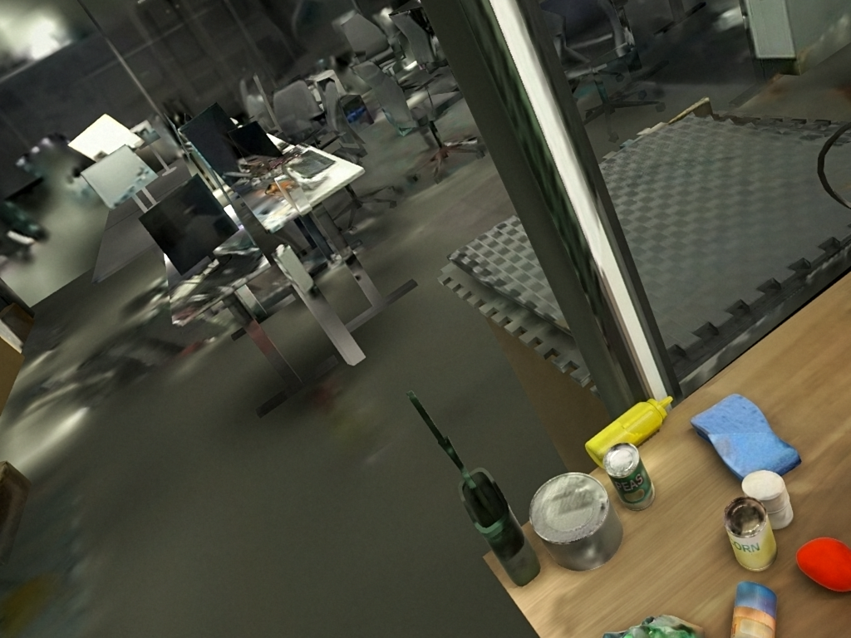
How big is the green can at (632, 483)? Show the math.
True size ≈ 7.9 cm
Edge pixels: (613, 445), (645, 509)
Apparent size = √((645 - 613)² + (509 - 445)²) = 72 px
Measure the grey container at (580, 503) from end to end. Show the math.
True size ≈ 10.9 cm
Edge pixels: (553, 477), (599, 567)
Apparent size = √((599 - 553)² + (567 - 477)²) = 101 px
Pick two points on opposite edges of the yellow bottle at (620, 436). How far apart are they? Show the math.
True size ≈ 9.7 cm
Edge pixels: (592, 459), (654, 411)
Apparent size = √((654 - 592)² + (459 - 411)²) = 78 px
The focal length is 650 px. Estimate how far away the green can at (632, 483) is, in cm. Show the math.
Depth = focal length · true size / apparent size = 650 · 7.9 / 72 = 71.3 cm
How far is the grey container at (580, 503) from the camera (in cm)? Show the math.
Depth = focal length · true size / apparent size = 650 · 10.9 / 101 = 70.1 cm
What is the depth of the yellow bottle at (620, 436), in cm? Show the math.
Depth = focal length · true size / apparent size = 650 · 9.7 / 78 = 80.8 cm
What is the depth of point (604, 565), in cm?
71.1
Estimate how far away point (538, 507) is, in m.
0.746
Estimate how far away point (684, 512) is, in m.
0.715
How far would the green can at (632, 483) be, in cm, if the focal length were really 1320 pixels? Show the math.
Depth = focal length · true size / apparent size = 1320 · 7.9 / 72 = 144.8 cm
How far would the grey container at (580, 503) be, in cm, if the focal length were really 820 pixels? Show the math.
Depth = focal length · true size / apparent size = 820 · 10.9 / 101 = 88.5 cm
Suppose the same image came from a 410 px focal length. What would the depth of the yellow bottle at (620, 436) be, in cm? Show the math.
Depth = focal length · true size / apparent size = 410 · 9.7 / 78 = 51.0 cm
